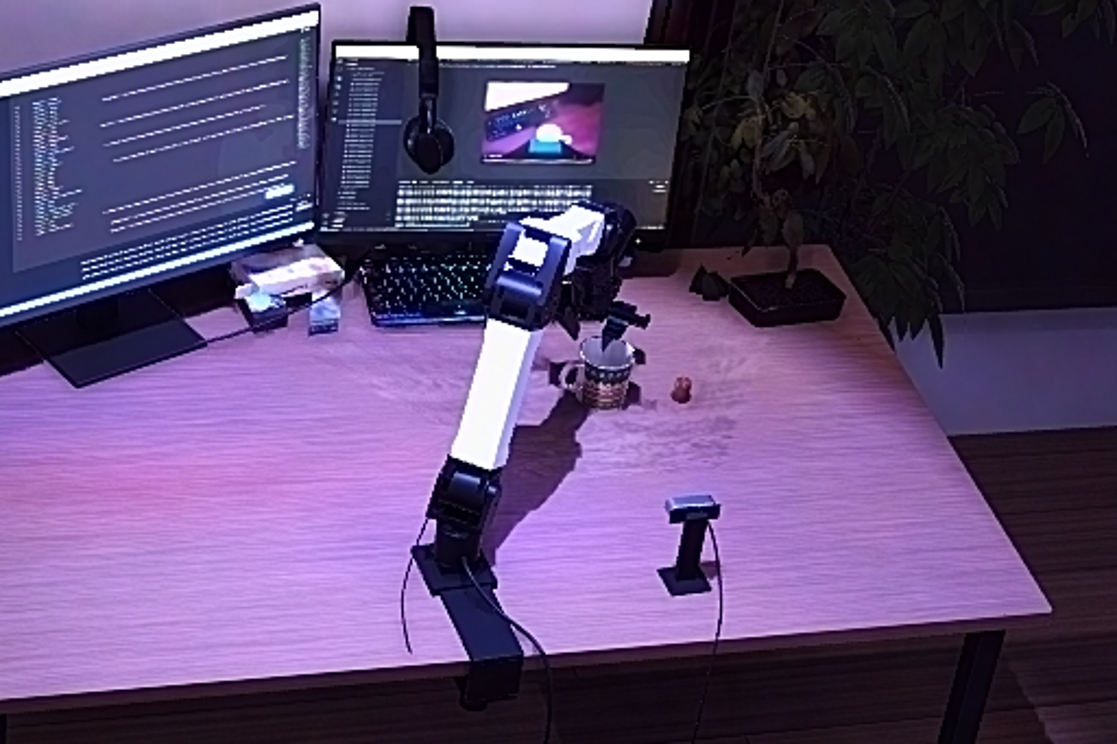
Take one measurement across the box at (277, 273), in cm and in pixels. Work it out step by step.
True span ~ 14.9 cm
Edge pixels: (235, 282), (335, 263)
Span in the image = sqrt((335 - 235)**2 + (282 - 263)**2) = 102 px
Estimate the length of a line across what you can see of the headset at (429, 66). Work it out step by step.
True span ~ 24.2 cm
Edge pixels: (429, 7), (429, 174)
Span in the image = 174 - 7 = 167 px
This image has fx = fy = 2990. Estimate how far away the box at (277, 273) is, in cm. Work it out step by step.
Distance = focal length * true span / span in the image = 2990 * 14.9 / 102 = 436.8 cm
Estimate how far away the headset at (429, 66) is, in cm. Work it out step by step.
Distance = focal length * true span / span in the image = 2990 * 24.2 / 167 = 433.3 cm
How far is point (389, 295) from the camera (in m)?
4.436
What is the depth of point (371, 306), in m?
4.435
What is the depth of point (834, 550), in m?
4.141
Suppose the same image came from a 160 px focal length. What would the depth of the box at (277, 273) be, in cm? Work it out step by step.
Distance = focal length * true span / span in the image = 160 * 14.9 / 102 = 23.4 cm
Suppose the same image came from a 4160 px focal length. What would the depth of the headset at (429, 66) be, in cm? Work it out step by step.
Distance = focal length * true span / span in the image = 4160 * 24.2 / 167 = 602.8 cm
